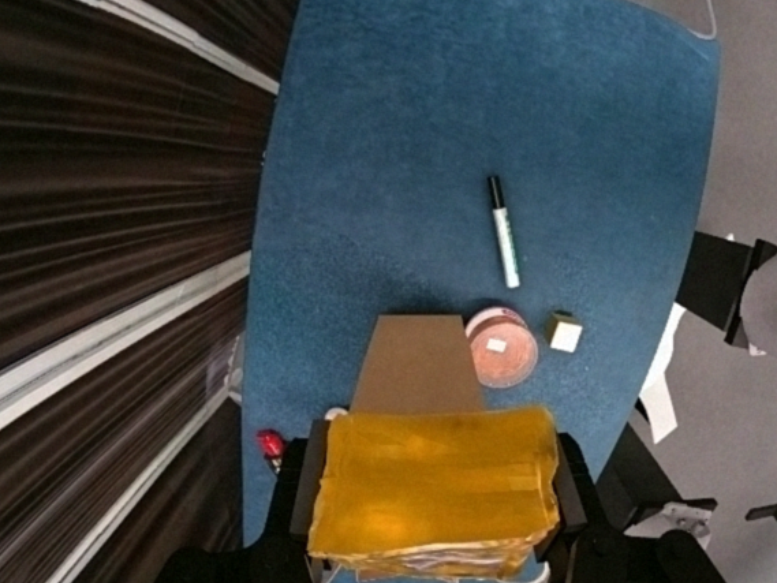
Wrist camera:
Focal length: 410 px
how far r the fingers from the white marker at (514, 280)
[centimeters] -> Measured from the fingertips, the white marker at (514, 280) is 40.4 centimeters away.
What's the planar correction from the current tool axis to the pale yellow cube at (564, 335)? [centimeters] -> The in-plane displacement from the gripper axis to the pale yellow cube at (564, 335) amounts to 19.4 centimeters right and 20.3 centimeters down.
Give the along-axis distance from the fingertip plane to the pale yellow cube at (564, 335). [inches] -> The remaining forward travel before the fingers are even with the pale yellow cube at (564, 335) is 12.6 inches.
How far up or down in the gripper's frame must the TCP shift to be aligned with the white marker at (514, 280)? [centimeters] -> In gripper coordinates, the vertical correction needed to align with the white marker at (514, 280) is 14.4 centimeters down.
